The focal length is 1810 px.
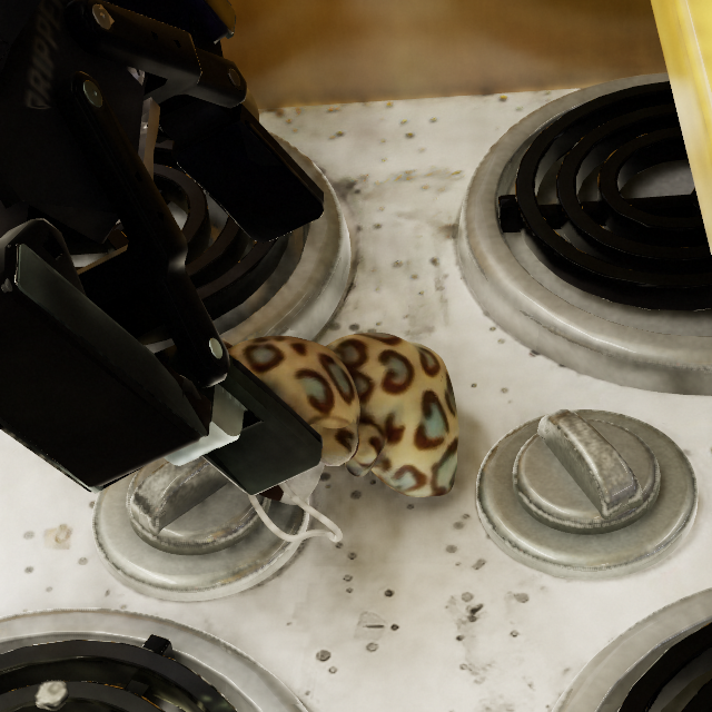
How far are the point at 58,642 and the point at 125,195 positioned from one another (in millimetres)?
106

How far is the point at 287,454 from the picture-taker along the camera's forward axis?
0.397 metres

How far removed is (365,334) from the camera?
0.442 meters

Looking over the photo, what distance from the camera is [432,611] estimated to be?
16.60 inches

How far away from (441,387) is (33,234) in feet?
0.451

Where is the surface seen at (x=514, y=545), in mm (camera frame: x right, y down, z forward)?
(38, 45, 429)

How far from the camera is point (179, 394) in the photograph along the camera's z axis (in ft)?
1.155

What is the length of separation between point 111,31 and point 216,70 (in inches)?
1.92

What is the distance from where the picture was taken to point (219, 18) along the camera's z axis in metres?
0.432

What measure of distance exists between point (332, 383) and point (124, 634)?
0.074 m

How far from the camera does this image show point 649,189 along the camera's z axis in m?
0.524

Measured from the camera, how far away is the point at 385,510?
44.7 centimetres

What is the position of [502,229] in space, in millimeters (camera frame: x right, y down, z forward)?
(42, -36, 514)

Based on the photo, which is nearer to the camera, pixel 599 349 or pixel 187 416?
pixel 187 416

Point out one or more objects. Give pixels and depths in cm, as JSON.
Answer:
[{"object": "stove knob", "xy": [561, 494], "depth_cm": 43.0}]

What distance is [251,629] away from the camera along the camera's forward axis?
42.2 cm

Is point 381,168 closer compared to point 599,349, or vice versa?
point 599,349
